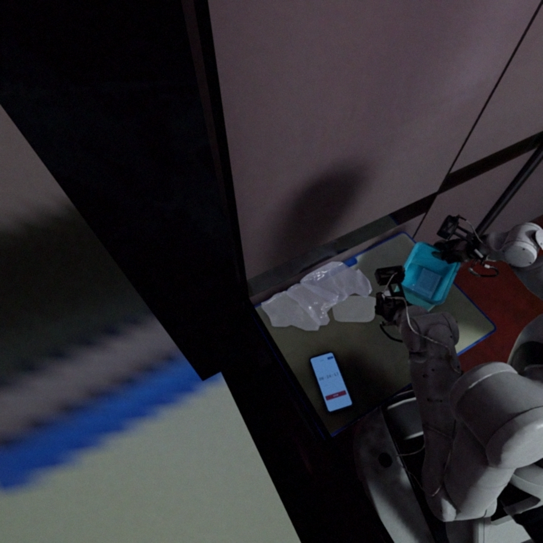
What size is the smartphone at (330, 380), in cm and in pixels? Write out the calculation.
True span: about 16.6 cm
Endpoints: (321, 354), (341, 410)
Span in pixels = sqrt((341 - 321)^2 + (410 - 354)^2) = 59 px
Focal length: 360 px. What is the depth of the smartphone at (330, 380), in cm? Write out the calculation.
Depth = focal length * true span / span in pixels = 360 * 16.6 / 59 = 101.3 cm
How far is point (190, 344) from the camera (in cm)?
140.8
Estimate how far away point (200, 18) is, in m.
0.41
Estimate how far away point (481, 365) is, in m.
0.56
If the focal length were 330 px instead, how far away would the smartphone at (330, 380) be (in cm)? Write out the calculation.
Depth = focal length * true span / span in pixels = 330 * 16.6 / 59 = 92.8 cm
